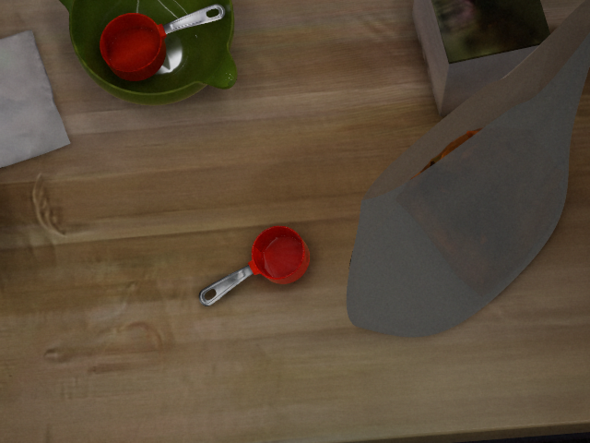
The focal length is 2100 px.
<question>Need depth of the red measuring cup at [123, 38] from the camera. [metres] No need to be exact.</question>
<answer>About 2.5 m</answer>
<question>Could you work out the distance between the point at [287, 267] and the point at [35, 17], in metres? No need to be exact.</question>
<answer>About 0.4 m</answer>
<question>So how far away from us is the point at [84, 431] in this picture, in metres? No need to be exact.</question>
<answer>About 2.3 m</answer>
